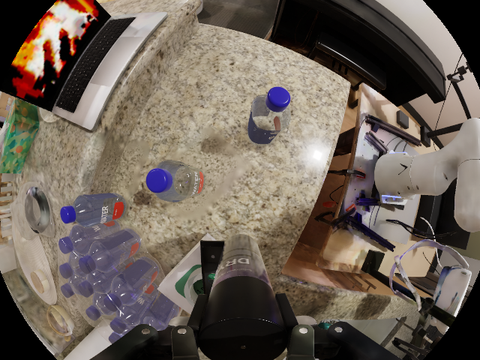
Question: how far in front of the tool tip is the loose water bottle at (183,187), along the approach
Use a full sentence.
Answer: The along-axis distance from the fingertips to the loose water bottle at (183,187) works out to 122mm.

Question: From the hand camera, give the spray can at (241,259)'s vertical offset from the gripper centerline. Use a full sentence.
Answer: Viewed through the wrist-mounted camera, the spray can at (241,259) is displaced vertically from the gripper's boresight by 24mm up.

Question: How far across, left or right, is the loose water bottle at (183,187) from the jaws? Use a full sentence.
Answer: The lateral move that lines the hand up with the loose water bottle at (183,187) is 80mm left.

Question: how far is the loose water bottle at (183,187) off the gripper line vertically in the hand cam
Use a full sentence.
Answer: The TCP, moving up or down in the tool frame to center on the loose water bottle at (183,187), needs to go 88mm up.

